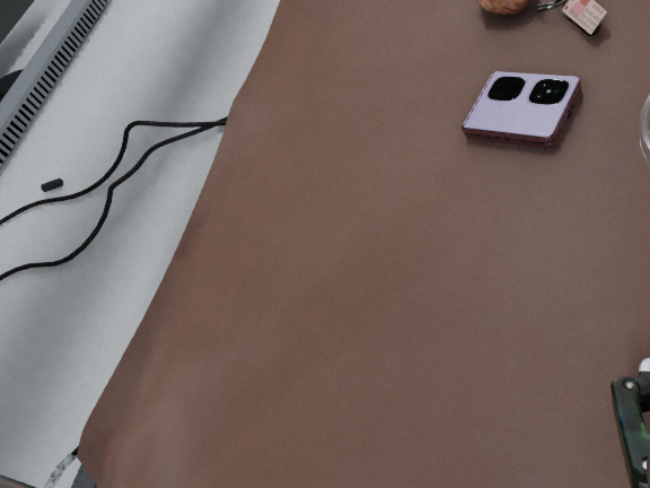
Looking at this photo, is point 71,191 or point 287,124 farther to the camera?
point 71,191

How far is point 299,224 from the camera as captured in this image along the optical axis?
604mm

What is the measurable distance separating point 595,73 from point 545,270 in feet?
0.697

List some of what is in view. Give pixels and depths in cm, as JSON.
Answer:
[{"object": "plush keychain", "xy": [577, 11], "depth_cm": 59.0}]

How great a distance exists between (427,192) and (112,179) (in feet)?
1.485

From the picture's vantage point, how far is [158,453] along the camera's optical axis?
0.505 meters

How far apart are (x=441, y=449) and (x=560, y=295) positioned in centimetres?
14.0

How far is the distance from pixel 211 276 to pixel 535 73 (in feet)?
1.176

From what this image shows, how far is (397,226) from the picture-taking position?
0.549m

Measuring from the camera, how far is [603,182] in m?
0.482

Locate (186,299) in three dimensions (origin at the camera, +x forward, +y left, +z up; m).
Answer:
(0.595, 0.130, -0.053)

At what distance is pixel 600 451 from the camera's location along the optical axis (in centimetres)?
37.3

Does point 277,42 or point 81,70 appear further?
point 81,70

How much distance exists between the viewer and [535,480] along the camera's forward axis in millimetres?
380

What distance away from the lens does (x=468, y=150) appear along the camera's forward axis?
564mm

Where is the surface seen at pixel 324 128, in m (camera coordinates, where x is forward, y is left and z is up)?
(0.674, 0.000, 0.125)

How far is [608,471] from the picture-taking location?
0.365 m

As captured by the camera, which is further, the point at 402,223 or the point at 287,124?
the point at 287,124
